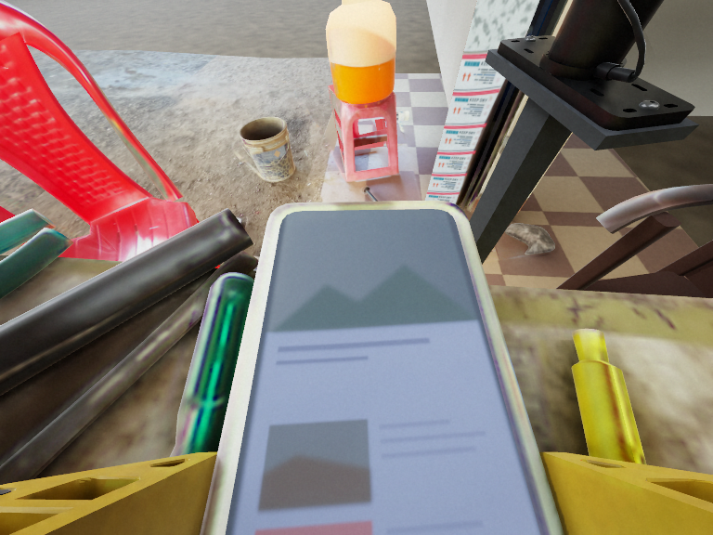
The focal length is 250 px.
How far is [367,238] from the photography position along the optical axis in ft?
0.31

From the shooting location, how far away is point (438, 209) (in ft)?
0.33

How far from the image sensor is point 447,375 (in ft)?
0.23

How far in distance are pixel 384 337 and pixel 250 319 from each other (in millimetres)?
42

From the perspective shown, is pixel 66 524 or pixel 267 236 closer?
pixel 66 524

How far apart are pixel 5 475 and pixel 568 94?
41.4cm

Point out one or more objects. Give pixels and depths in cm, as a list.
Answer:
- dark grey rod (118,285): 11.0 cm
- long grey-brown bar (42,452): 9.0 cm
- green handled pliers (20,227): 15.1 cm

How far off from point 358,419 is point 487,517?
34 millimetres

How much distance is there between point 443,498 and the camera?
0.184 ft

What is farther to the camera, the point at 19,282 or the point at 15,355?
the point at 19,282

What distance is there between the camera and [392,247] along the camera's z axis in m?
0.09

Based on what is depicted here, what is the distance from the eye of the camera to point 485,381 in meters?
0.07

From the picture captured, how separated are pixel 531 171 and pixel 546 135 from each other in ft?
0.16

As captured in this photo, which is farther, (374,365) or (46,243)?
(46,243)

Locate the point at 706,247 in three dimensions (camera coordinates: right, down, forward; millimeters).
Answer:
(715, -41, 504)

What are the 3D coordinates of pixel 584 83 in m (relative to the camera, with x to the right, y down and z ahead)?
(0.209, -0.169, 0.226)

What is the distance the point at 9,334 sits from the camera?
0.317 feet

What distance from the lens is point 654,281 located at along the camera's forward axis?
547 millimetres
